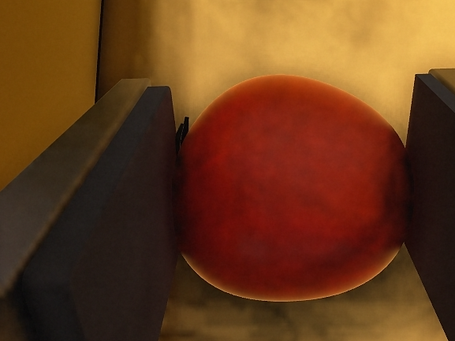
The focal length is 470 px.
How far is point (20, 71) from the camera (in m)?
0.07
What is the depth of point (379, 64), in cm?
9.4
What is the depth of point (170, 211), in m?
0.06
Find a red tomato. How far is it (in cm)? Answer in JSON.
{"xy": [296, 226], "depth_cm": 5.6}
